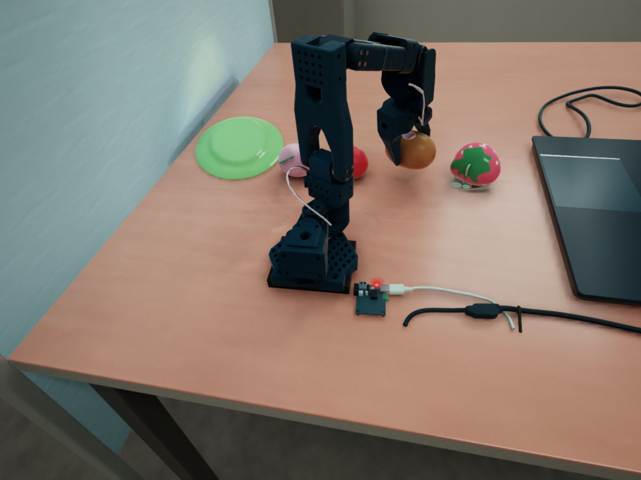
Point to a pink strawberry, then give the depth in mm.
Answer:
(474, 158), 582 mm

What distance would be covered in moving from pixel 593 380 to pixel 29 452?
1360mm

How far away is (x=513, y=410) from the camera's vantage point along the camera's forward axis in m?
0.369

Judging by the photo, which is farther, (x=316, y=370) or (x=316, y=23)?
(x=316, y=23)

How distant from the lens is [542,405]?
0.371 metres

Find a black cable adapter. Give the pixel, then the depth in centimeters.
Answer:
(481,313), 43.4 centimeters

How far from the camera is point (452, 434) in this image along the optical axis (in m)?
0.358

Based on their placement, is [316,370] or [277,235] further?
[277,235]

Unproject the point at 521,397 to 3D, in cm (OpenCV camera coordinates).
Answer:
(18.7, 14.7, 37.7)

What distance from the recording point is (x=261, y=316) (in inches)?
18.36

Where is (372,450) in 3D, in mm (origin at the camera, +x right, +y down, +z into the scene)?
(136, 548, 1053)

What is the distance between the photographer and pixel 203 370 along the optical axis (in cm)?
42.1

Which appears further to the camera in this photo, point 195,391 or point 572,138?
point 572,138

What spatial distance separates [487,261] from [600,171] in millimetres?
251

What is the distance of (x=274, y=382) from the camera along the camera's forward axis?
0.406 meters

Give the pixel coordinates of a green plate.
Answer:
[238, 158]

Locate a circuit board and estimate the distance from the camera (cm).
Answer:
(366, 296), 46.8 cm

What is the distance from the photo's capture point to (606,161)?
0.605 meters

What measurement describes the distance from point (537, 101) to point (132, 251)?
78.1cm

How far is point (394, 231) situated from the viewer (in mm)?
554

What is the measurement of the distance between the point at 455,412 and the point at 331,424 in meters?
0.116
